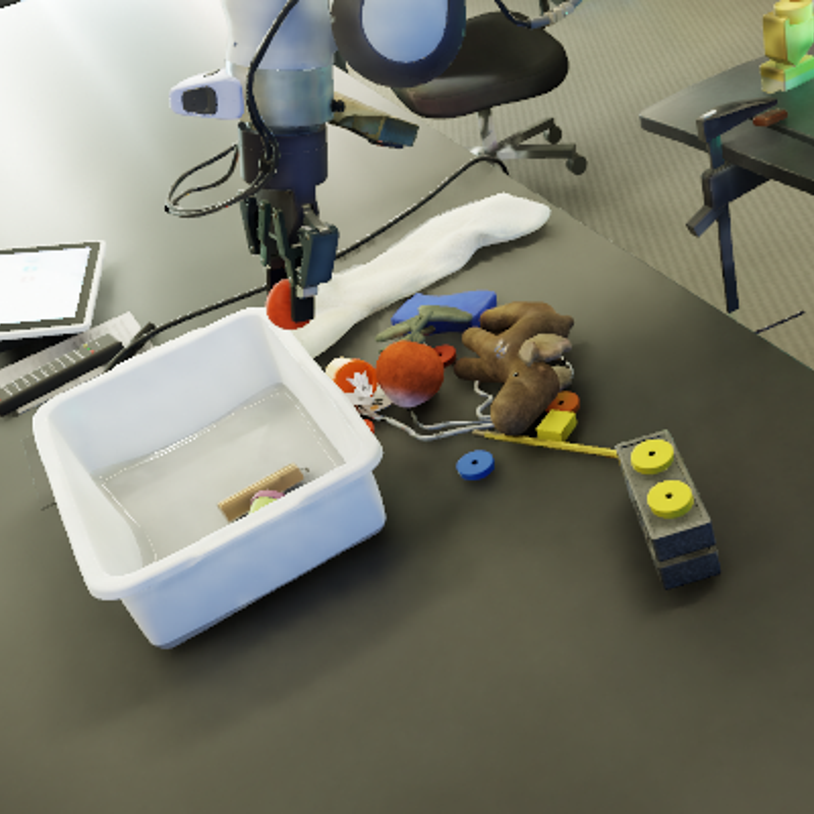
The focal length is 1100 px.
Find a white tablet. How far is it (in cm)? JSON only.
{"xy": [33, 289], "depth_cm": 148.9}
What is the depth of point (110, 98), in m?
2.312
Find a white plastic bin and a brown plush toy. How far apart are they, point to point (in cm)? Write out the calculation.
White plastic bin: at (202, 405), depth ≈ 120.9 cm
Brown plush toy: at (526, 377), depth ≈ 107.7 cm
Gap across the image ≈ 36.1 cm
Depth gap = 120.9 - 107.7 = 13.2 cm
Straight-line distance = √(gap across the image² + depth gap²) = √(36.1² + 13.2²) = 38.4 cm
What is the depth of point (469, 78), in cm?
275.2
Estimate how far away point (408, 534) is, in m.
1.008
